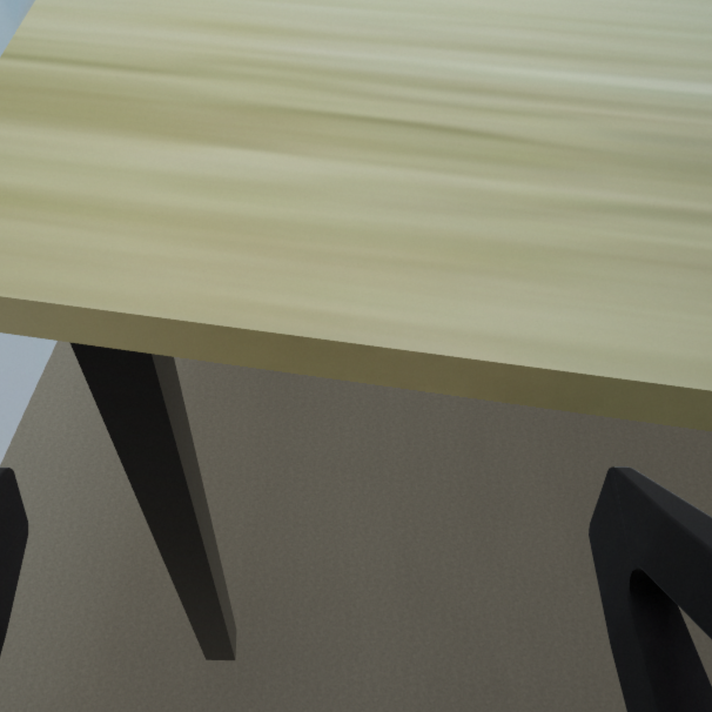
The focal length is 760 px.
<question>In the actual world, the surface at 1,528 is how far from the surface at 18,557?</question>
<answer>0.9 cm</answer>
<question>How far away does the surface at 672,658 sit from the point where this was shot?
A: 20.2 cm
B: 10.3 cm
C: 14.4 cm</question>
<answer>B</answer>
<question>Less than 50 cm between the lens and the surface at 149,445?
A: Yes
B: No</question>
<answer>A</answer>
